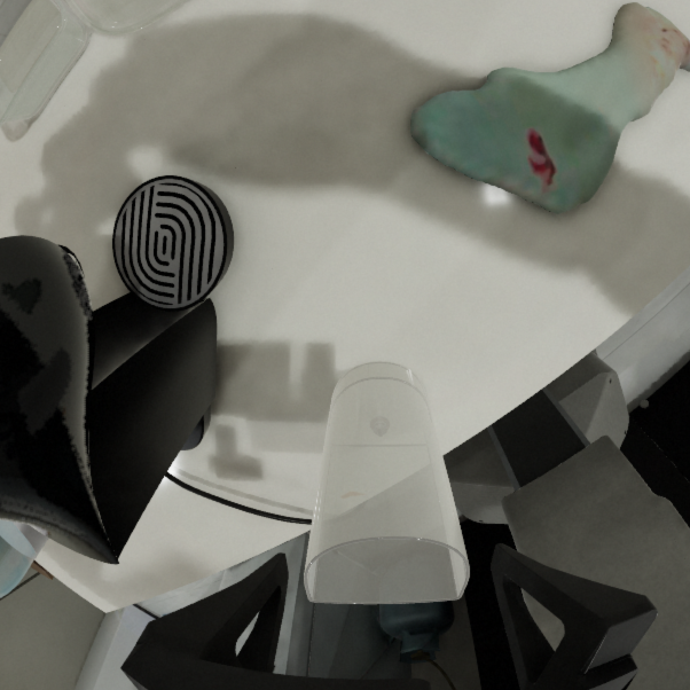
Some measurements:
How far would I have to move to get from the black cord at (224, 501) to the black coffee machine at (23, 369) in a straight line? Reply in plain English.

Close to 31.2 cm.

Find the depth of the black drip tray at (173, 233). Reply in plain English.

26.5 cm, roughly.

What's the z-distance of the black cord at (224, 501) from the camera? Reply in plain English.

Roughly 34.5 cm.

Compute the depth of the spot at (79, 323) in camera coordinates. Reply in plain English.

That's 11.1 cm.

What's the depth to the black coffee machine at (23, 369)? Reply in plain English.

It's 7.9 cm away.

